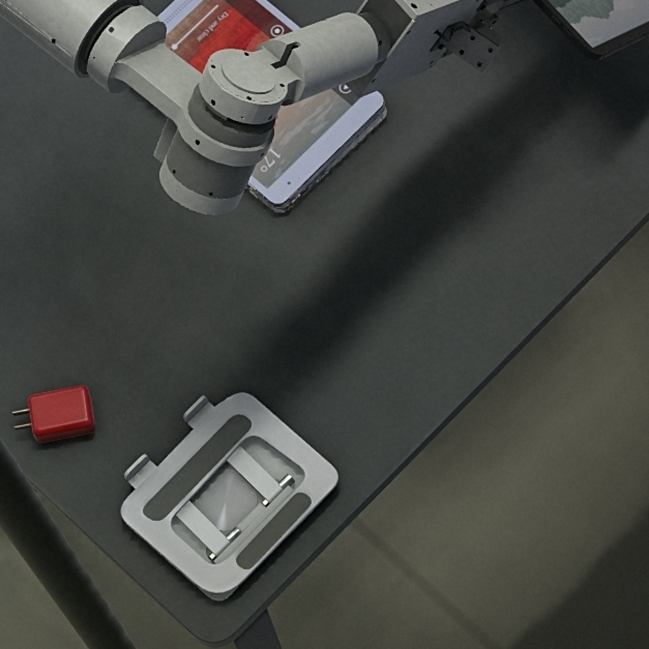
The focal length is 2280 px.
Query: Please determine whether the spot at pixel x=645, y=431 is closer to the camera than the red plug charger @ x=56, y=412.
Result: no
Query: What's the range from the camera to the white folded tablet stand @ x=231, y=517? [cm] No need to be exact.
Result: around 180 centimetres
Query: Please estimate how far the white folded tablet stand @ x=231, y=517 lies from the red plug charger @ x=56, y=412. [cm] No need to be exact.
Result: around 16 centimetres
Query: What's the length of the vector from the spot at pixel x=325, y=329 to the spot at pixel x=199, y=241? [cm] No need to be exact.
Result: around 13 centimetres
